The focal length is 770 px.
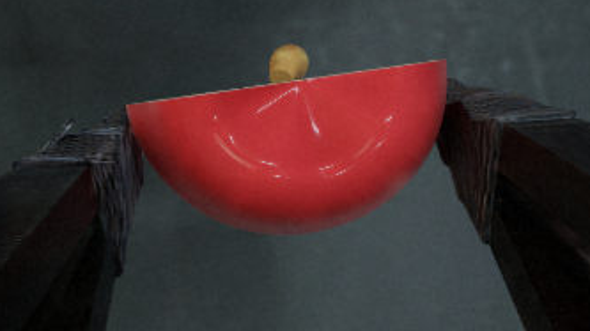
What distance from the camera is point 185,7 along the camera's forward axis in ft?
0.816

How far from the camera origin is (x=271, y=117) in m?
0.111

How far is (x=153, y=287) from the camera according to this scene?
26.2 cm

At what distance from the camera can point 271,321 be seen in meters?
0.267

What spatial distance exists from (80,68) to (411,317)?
5.51 inches

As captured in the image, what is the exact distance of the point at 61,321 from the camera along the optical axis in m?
0.116

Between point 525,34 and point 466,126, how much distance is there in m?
0.141

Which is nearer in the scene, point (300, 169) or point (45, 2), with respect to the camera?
point (300, 169)

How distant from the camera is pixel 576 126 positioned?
0.375 feet

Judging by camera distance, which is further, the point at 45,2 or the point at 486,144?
the point at 45,2

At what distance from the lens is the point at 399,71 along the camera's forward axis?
111 mm

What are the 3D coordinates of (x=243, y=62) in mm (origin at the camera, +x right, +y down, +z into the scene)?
(-17, -34, 253)

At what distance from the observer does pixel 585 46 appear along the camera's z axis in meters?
0.259

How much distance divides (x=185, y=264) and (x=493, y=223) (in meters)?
0.151

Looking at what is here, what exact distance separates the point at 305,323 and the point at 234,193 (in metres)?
0.164

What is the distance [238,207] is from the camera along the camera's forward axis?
115mm

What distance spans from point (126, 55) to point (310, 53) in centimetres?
6.1

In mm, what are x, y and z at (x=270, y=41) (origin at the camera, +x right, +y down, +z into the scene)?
(-8, -41, 252)

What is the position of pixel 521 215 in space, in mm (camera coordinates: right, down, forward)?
(36, 8, 126)

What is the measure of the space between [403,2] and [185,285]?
0.120 meters
